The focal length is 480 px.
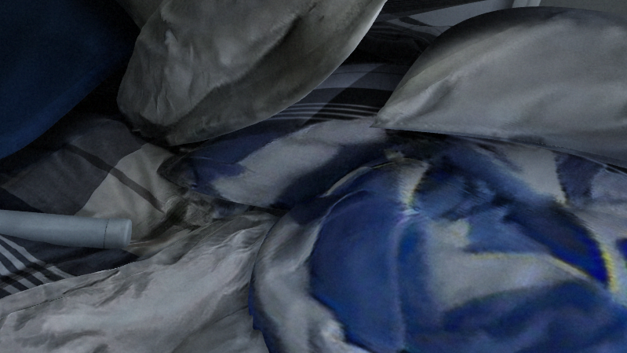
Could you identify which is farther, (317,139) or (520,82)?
(317,139)

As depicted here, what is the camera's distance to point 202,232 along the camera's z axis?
0.434m

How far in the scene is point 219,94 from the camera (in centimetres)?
47.2

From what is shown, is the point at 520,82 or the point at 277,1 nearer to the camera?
the point at 277,1

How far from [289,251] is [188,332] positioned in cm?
10.0

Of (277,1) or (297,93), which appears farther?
(297,93)

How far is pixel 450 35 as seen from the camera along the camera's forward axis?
64.4 centimetres

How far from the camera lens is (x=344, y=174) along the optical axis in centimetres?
48.0

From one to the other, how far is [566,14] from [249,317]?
20.61 inches

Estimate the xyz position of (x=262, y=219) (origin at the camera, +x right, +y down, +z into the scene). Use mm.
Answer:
(-50, 42, 466)

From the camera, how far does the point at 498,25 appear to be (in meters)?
0.583

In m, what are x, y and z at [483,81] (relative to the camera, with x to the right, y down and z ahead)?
(0.157, -0.088, 0.450)

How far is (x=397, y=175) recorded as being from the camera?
456mm

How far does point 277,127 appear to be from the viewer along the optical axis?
541 mm

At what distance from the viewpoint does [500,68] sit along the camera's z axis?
46.5cm

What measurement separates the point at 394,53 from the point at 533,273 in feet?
2.278

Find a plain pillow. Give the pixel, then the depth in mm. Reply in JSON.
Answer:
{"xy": [202, 33], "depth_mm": 442}

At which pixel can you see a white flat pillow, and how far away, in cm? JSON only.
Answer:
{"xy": [555, 78], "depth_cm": 43.5}

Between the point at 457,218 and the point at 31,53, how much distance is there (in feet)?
1.773
